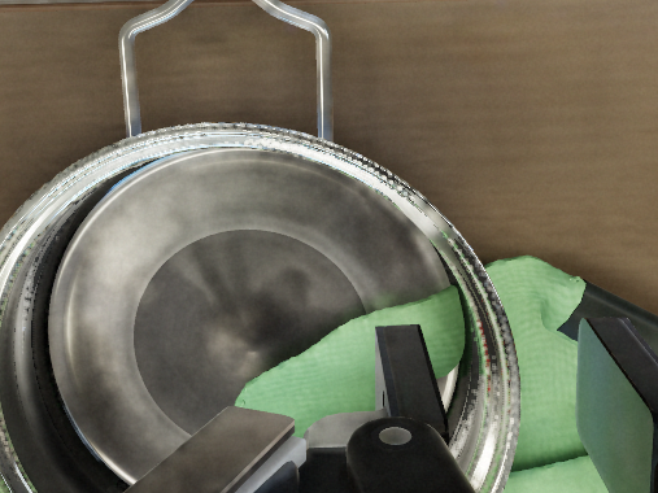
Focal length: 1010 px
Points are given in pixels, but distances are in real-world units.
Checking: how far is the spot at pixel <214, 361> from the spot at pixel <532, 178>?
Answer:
7.4 centimetres
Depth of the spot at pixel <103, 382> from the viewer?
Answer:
20.8 centimetres
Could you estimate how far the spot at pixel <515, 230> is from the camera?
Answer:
20.3 centimetres
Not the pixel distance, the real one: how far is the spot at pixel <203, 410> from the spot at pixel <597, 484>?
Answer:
8.2 centimetres
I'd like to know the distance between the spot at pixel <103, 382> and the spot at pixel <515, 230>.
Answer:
9.0 centimetres
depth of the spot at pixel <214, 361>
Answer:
20.5 centimetres
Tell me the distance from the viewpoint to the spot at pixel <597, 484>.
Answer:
20.6 centimetres
